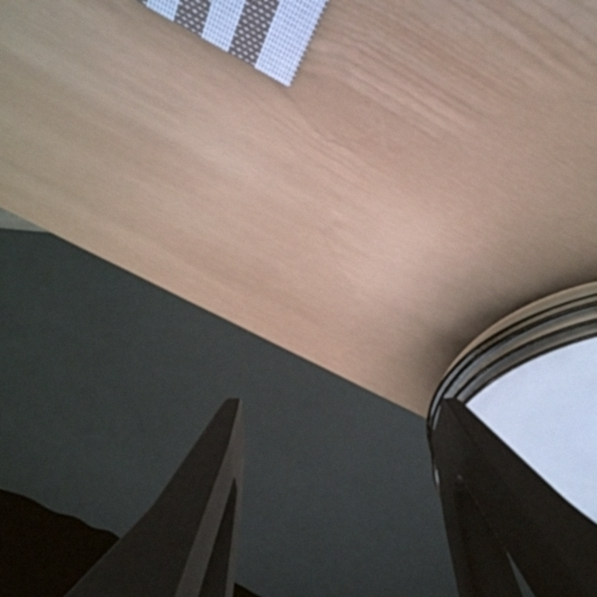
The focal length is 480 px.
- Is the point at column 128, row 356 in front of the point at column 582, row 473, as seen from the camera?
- no
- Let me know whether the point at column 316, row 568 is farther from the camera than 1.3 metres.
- yes
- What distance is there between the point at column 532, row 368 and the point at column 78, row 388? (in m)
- That's roughly 1.44 metres.
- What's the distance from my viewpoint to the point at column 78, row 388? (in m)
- 1.41 metres, roughly.
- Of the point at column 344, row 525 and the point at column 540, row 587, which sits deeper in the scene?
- Farther: the point at column 344, row 525
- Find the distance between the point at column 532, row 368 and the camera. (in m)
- Somewhere near 0.21 metres.
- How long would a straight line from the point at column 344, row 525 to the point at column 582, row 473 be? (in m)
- They're about 1.51 metres apart.
